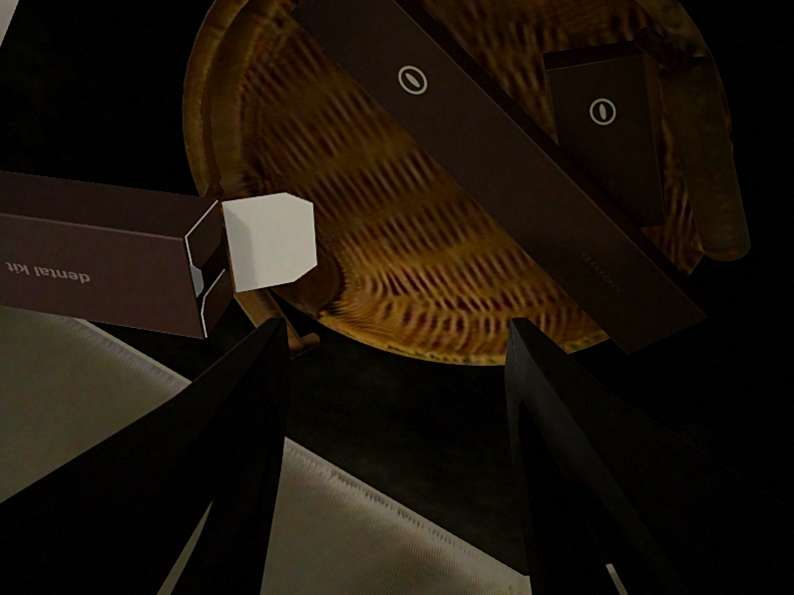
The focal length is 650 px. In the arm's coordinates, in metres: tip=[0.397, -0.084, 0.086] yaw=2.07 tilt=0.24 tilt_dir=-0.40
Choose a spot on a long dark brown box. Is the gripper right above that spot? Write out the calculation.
Long dark brown box: at (84, 274)
Spot straight below the gripper: (483, 15)
Error right in the picture ≈ -0.080 m
Error up in the picture ≈ -0.017 m
Picture right, in the arm's axes = (cos(yaw), sin(yaw)) = (cos(2.07), sin(2.07)) = (-0.479, 0.878)
Picture up, in the arm's axes = (-sin(yaw), cos(yaw)) = (-0.878, -0.479)
Move = error right × picture right + error up × picture up = -0.080 × (-0.479, 0.878) + (-0.017) × (-0.878, -0.479) = (0.053, -0.062) m
Goal = tip + move = (0.397, -0.084) + (0.053, -0.062) = (0.450, -0.146) m
Length of the move = √(0.053² + (-0.062)²) = 0.082 m
Lined up (within 0.02 m)? 0.082 ≥ 0.02, so no
